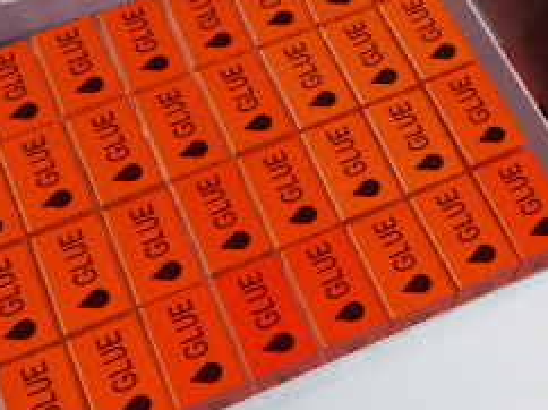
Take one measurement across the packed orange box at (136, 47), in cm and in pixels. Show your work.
Physical span ≈ 2.2 cm
Opposite edges: (115, 57), (171, 33)
Span in pixels = √((171 - 115)² + (57 - 33)²) = 61 px
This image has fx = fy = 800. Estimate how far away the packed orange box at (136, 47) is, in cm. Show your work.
Distance from the camera = focal length · physical span / span in pixels = 800 · 2.2 / 61 = 28.9 cm
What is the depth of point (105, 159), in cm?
27.8
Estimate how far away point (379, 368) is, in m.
0.257
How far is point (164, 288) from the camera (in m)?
0.263
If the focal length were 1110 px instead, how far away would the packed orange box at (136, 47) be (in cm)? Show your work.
Distance from the camera = focal length · physical span / span in pixels = 1110 · 2.2 / 61 = 40.0 cm
